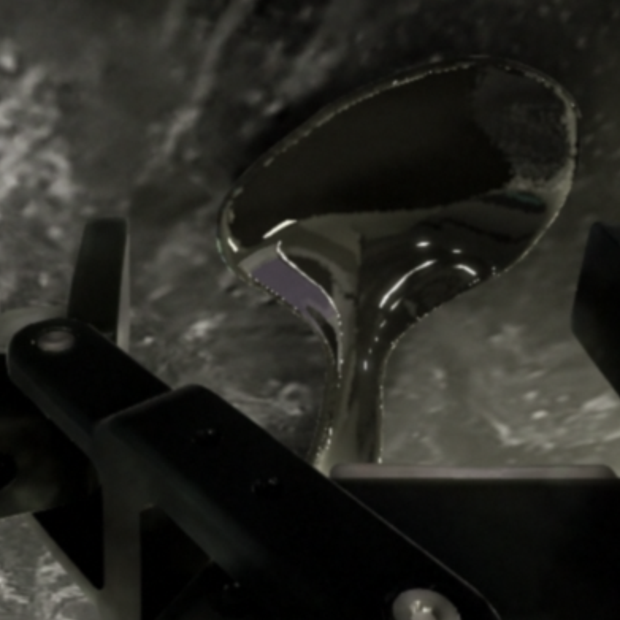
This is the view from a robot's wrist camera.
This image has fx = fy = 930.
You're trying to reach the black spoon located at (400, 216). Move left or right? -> right
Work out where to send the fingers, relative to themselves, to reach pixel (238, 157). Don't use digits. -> nineteen millimetres to the left / fourteen millimetres up / six millimetres forward
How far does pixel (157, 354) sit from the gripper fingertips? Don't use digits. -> sixty millimetres
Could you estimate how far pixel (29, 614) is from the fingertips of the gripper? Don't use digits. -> two hundred twelve millimetres
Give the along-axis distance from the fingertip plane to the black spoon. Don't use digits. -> six millimetres
